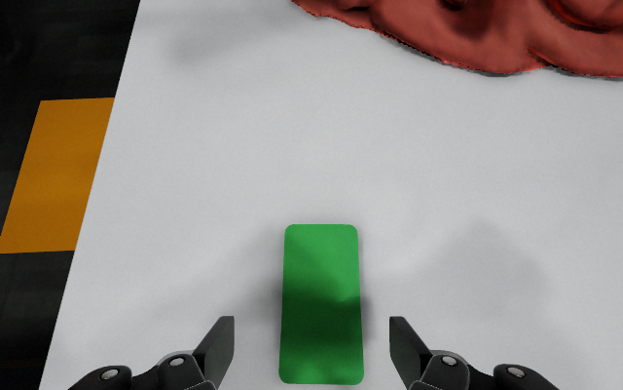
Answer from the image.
Question: The spot at pixel (483, 315), left of the hand or right of it?
Answer: It's right for the spot at pixel (483, 315).

Question: Is 2 centimeters more than the distance from the fingertips to the green block at (325, 330)?
Answer: No

Question: vertical offset, wrist-cam image, gripper line to the spot at pixel (127, 357)
A rough figure will do.
Answer: Move 4 centimeters down.

Question: In a straight line, how far is the spot at pixel (598, 14) from the fingertips? A rough figure will do.
Answer: Around 38 centimeters, I'd say.

